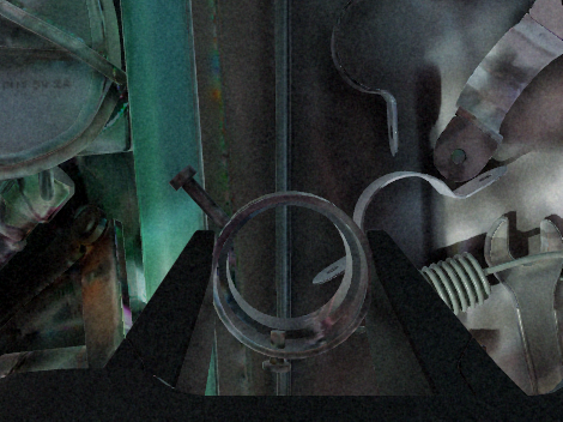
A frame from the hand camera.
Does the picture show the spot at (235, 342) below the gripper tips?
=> Yes.
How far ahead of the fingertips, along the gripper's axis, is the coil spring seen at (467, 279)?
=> 5.4 cm.
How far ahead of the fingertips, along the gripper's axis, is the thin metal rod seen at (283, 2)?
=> 11.7 cm.
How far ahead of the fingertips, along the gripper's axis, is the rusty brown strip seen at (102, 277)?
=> 4.9 cm.
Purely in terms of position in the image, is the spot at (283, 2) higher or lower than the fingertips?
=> Higher.
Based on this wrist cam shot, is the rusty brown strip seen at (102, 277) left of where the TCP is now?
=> Yes.
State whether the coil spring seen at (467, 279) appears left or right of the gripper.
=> Right.
